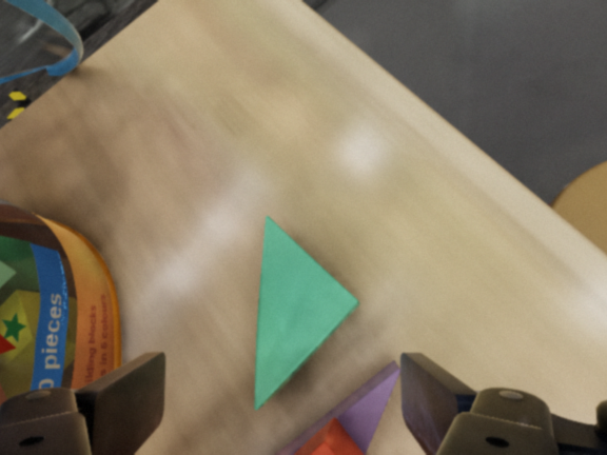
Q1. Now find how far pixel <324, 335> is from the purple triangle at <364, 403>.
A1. 3.6 cm

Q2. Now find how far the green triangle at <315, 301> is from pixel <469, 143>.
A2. 14.6 cm

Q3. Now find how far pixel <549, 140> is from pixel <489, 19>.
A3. 55.8 cm

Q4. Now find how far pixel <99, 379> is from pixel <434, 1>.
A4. 175.8 cm

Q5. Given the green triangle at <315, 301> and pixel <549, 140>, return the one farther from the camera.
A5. pixel <549, 140>

